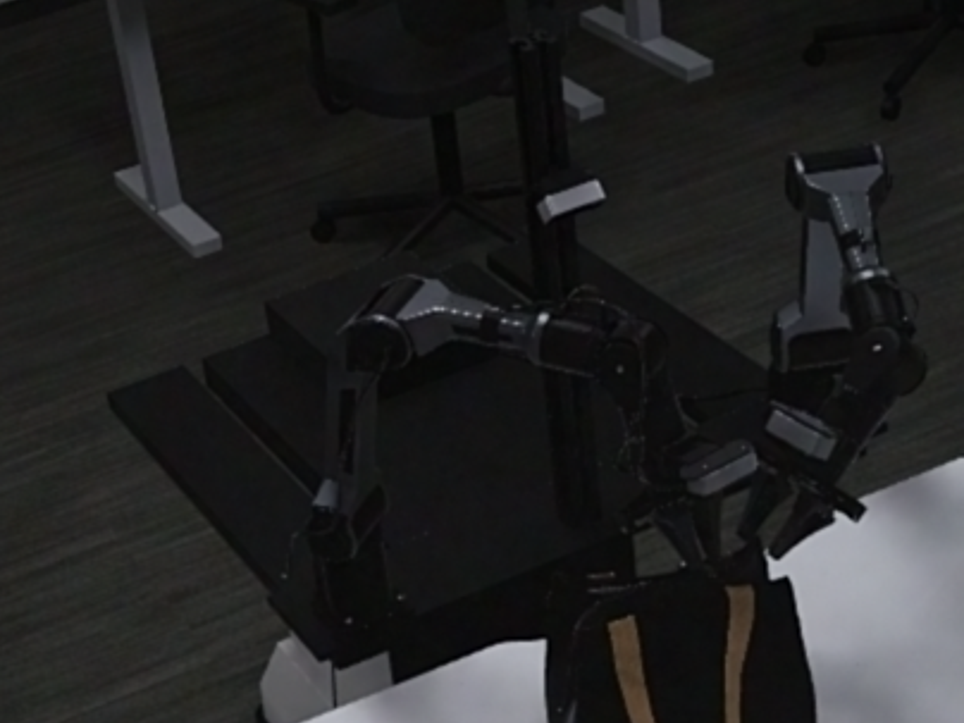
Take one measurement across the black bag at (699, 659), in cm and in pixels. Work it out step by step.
True size ≈ 27.4 cm
Edges: (544, 690), (803, 640)
Apparent size = sqrt((803 - 544)^2 + (690 - 640)^2) = 264 px
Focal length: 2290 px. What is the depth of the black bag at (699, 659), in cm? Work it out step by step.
Depth = focal length * true size / apparent size = 2290 * 27.4 / 264 = 237.7 cm
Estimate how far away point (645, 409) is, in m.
2.224
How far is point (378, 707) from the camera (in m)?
2.528
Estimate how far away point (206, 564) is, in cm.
415.8
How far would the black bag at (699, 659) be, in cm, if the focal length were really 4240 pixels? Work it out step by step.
Depth = focal length * true size / apparent size = 4240 * 27.4 / 264 = 440.1 cm
